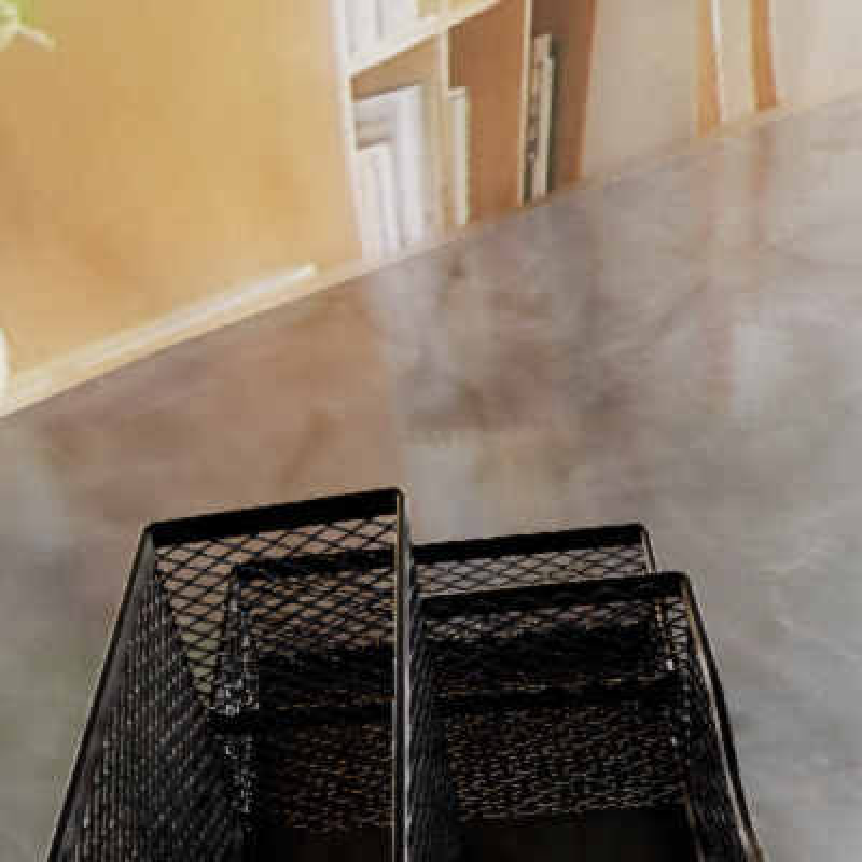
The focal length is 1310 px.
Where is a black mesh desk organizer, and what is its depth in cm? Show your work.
Location: (425, 748)
Endpoints: (99, 674), (719, 674)
Apparent span = 719 − 99 = 620 px
True span ≈ 11.5 cm
Depth = focal length × true span ÷ apparent span = 1310 × 11.5 ÷ 620 = 24.3 cm
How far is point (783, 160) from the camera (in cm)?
56.1
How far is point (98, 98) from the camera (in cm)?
45.5
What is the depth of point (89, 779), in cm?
20.3
